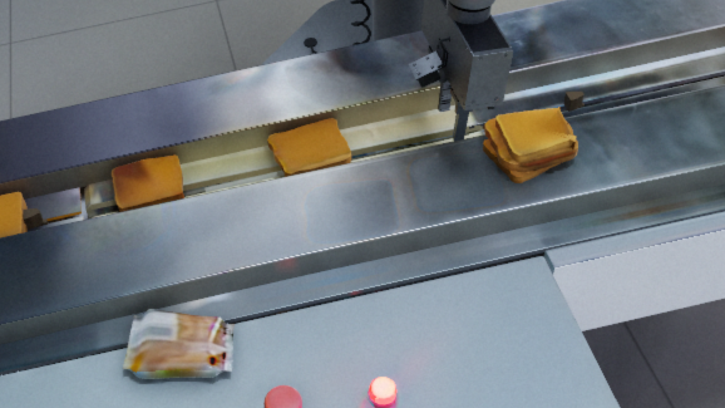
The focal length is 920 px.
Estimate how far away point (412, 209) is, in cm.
104.1
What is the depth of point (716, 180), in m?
1.057
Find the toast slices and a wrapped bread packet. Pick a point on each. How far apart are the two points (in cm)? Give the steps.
Toast slices: pixel (528, 138), depth ≈ 104.3 cm
Wrapped bread packet: pixel (162, 348), depth ≈ 96.1 cm
Offset in the image plane ≈ 46.3 cm
Depth offset = 104.3 − 96.1 = 8.2 cm
Total distance = √(offset in the image plane² + depth offset²) = √(46.3² + 8.2²) = 47.0 cm
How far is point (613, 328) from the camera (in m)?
1.800
